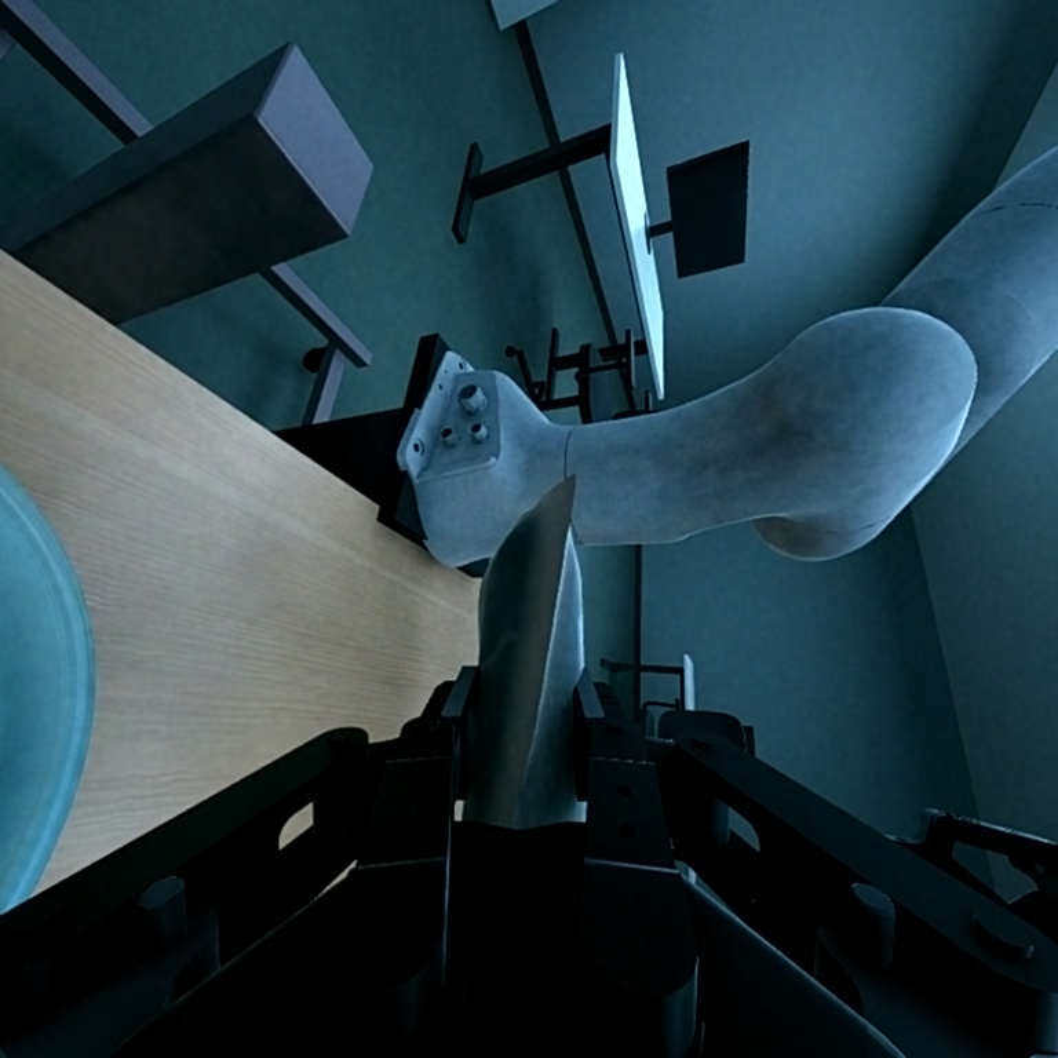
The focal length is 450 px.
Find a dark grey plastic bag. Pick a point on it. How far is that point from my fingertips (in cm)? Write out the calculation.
Where the fingertips would meet: pixel (524, 704), depth ≈ 14.3 cm
Dark grey plastic bag: pixel (539, 593), depth ≈ 13.1 cm
Ahead = object depth − fingertip depth = 13.1 − 14.3 = -1.2 cm
Right of the fingertips ≈ 0.4 cm
Down from the fingertips ≈ -3.7 cm
Total distance = √(ahead² + right² + down²) = √((-1.2)² + 0.4² + (-3.7)²) = 3.9 cm
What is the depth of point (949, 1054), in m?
0.050
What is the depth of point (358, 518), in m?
0.364
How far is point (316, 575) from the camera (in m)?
0.322
